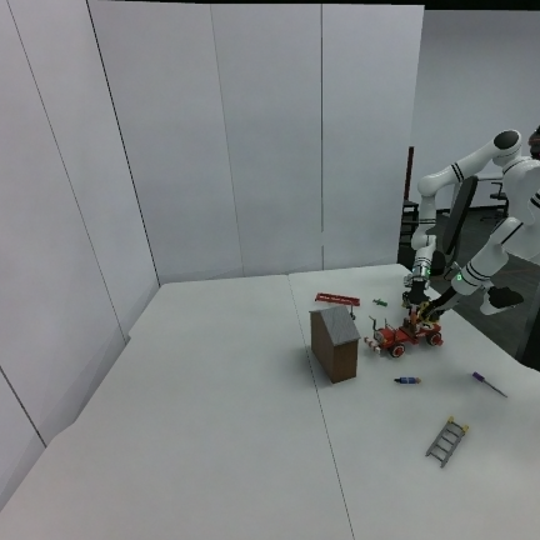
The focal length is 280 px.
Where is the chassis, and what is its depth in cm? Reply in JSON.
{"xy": [394, 334], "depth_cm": 81.4}
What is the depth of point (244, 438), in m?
0.605
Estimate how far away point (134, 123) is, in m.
1.088
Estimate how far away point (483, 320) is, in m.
2.235
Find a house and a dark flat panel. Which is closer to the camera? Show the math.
House: pixel (340, 348), depth ≈ 69.6 cm
Dark flat panel: pixel (471, 183), depth ≈ 178.6 cm
Depths: 69.6 < 178.6
Answer: house
